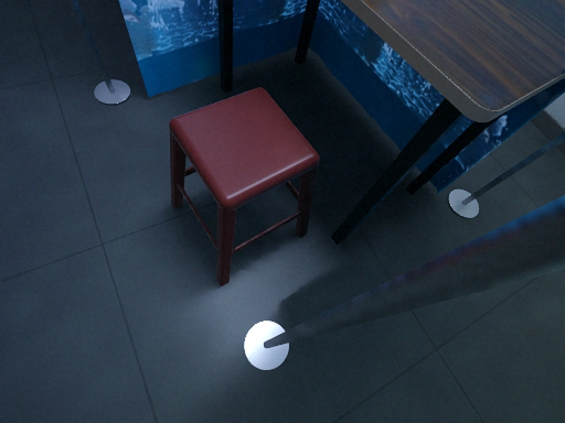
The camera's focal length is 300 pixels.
> Distance from camera to point column 503, row 342 minus distance to the red stool at column 249, row 138: what is it?
Options: 132.1 centimetres | 68.9 centimetres | 35.9 centimetres | 18.7 centimetres
35.9 centimetres
> depth from camera for point column 319, row 111
Options: 141.0 centimetres | 267.7 centimetres
141.0 centimetres
> Give me the depth of point column 27, row 183.
Options: 64.5 centimetres | 103.9 centimetres | 40.0 centimetres | 167.6 centimetres
103.9 centimetres
> Would you say point column 414, row 315 or point column 297, row 141 is farther from the camera?
Options: point column 414, row 315 | point column 297, row 141
point column 414, row 315
> What's the camera depth reading for point column 91, row 154?
Options: 112.6 centimetres | 182.0 centimetres | 69.6 centimetres | 294.2 centimetres
112.6 centimetres
